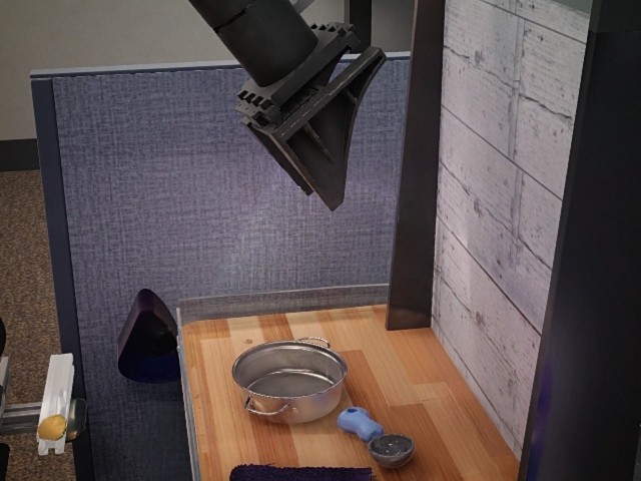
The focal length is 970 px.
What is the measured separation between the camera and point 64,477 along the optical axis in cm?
156.9

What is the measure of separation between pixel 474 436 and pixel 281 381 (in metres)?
0.176

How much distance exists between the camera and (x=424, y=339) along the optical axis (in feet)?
3.006

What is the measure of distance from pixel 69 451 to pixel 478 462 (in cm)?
107.0

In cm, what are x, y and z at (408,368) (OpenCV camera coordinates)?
(7.8, 11.4, 86.6)

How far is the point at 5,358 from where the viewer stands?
0.884 m

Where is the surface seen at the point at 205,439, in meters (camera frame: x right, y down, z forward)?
(-0.091, 0.157, 0.764)

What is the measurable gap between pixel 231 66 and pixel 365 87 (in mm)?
255

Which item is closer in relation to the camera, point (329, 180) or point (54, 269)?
point (329, 180)

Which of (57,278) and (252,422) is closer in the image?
(252,422)

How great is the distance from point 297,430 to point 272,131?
0.248 m

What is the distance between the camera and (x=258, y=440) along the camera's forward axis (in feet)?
2.502

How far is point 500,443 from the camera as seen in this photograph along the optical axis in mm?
757

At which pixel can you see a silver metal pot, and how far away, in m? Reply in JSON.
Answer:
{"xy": [314, 385], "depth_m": 0.837}

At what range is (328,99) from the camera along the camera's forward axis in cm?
68.3

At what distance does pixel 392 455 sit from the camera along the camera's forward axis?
71.1 centimetres

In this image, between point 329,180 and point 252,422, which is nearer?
point 329,180

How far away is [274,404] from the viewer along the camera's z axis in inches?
30.47
